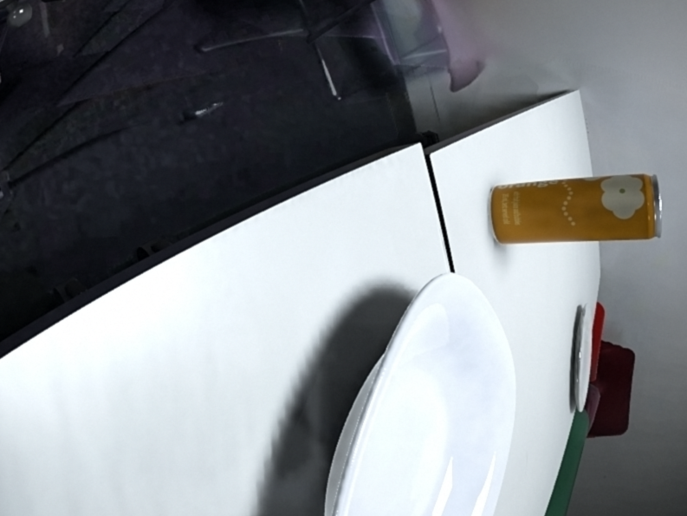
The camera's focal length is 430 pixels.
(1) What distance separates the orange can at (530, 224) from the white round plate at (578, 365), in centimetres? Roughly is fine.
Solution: Straight line: 60 centimeters.
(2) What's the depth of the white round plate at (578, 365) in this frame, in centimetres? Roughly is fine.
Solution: About 78 centimeters from the camera.
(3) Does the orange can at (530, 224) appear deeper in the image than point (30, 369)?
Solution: yes
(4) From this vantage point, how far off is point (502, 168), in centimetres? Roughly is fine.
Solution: About 42 centimeters from the camera.
